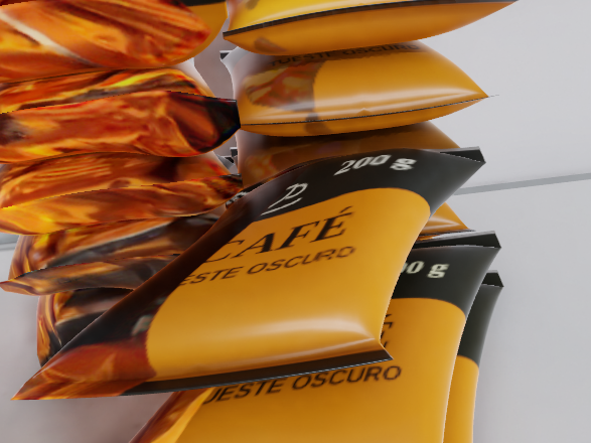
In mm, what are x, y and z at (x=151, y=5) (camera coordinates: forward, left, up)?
(166, 51, 76)

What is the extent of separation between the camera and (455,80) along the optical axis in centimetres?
22.2

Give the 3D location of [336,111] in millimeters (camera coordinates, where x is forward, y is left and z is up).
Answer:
(217, -18, 49)

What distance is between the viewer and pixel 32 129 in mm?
185

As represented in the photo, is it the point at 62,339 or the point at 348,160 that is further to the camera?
the point at 62,339

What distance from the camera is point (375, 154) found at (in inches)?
8.16

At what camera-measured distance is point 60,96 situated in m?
0.188

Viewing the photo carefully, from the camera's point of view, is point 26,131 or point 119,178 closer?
point 26,131

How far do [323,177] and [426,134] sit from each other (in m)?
0.074

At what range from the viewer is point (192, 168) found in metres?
0.214

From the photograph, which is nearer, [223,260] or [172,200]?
[223,260]

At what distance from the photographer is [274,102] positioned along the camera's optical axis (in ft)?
0.703

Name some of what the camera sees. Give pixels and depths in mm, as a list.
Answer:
- orange coffee bag (300, 246): 164 mm

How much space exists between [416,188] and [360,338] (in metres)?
0.073

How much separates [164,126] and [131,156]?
0.117 feet

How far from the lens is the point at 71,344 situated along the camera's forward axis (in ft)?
0.468

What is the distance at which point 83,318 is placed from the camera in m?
0.243

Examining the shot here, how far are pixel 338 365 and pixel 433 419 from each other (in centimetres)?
4.3
